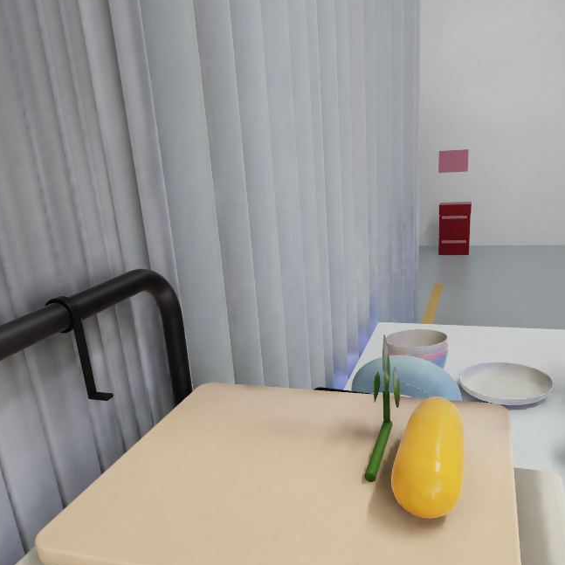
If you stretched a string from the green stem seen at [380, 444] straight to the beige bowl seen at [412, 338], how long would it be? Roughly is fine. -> ~98 centimetres
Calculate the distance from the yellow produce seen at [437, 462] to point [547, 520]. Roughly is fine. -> ~9 centimetres
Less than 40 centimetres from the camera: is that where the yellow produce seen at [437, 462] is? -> Yep
